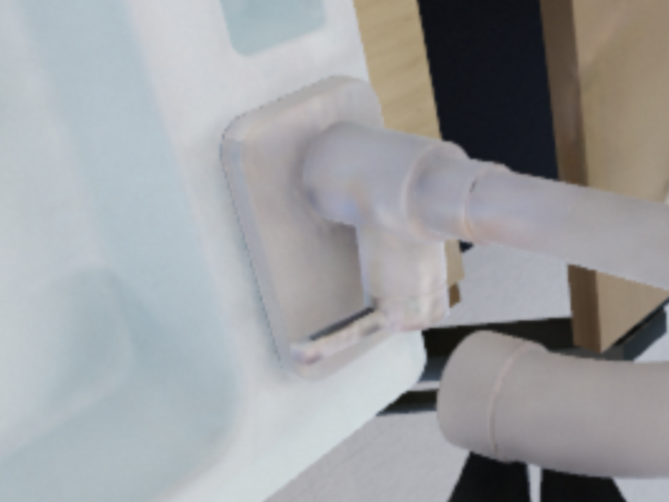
range to pixel column 248, row 253 ... 30.3 cm
pixel column 609, row 145 camera distance ... 41.6 cm
depth of pixel column 597, row 296 ... 43.4 cm
viewer distance to pixel column 76, row 407 ... 34.2 cm
pixel column 61, row 185 z-depth ... 32.7 cm
depth at pixel column 599, row 89 ... 40.4 cm
depth of pixel column 256, row 26 ... 31.6 cm
